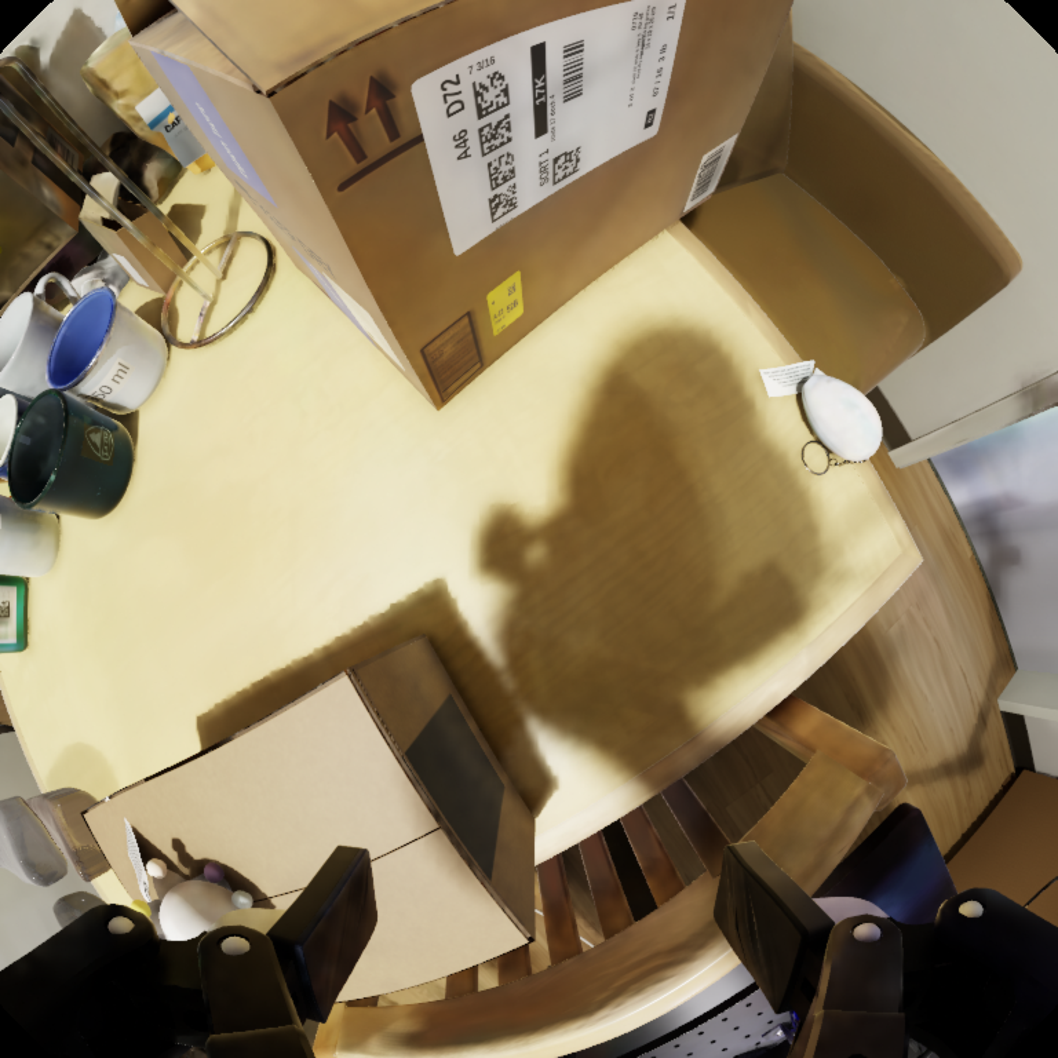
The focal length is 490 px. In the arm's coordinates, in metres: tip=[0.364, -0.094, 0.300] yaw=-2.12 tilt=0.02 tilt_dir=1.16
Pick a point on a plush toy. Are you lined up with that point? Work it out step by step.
Plush toy: pixel (845, 431)
Spot straight below the gripper: (539, 690)
Error right in the image ≈ 0.222 m
Error up in the image ≈ 0.174 m
Image right, in the arm's axes = (cos(yaw), sin(yaw)) = (cos(-2.12), sin(-2.12)) = (-0.522, -0.853)
Image up, in the arm's axes = (-sin(yaw), cos(yaw)) = (0.853, -0.522)
Move = error right × image right + error up × image up = 0.222 × (-0.522, -0.853) + 0.174 × (0.853, -0.522) = (0.033, -0.280) m
Target = tip + move = (0.364, -0.094) + (0.033, -0.280) = (0.397, -0.374) m
Length of the move = √(0.033² + (-0.280)²) = 0.282 m
Lined up (within 0.02 m)? 0.282 ≥ 0.02, so no
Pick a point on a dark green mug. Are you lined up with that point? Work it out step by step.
Dark green mug: pixel (79, 478)
Spot straight below the gripper: (539, 690)
Error right in the image ≈ -0.369 m
Error up in the image ≈ 0.142 m
Image right, in the arm's axes = (cos(yaw), sin(yaw)) = (cos(-2.12), sin(-2.12)) = (-0.522, -0.853)
Image up, in the arm's axes = (-sin(yaw), cos(yaw)) = (0.853, -0.522)
Move = error right × image right + error up × image up = -0.369 × (-0.522, -0.853) + 0.142 × (0.853, -0.522) = (0.314, 0.241) m
Target = tip + move = (0.364, -0.094) + (0.314, 0.241) = (0.678, 0.147) m
Length of the move = √(0.314² + 0.241²) = 0.396 m
Lined up (within 0.02 m)? 0.396 ≥ 0.02, so no
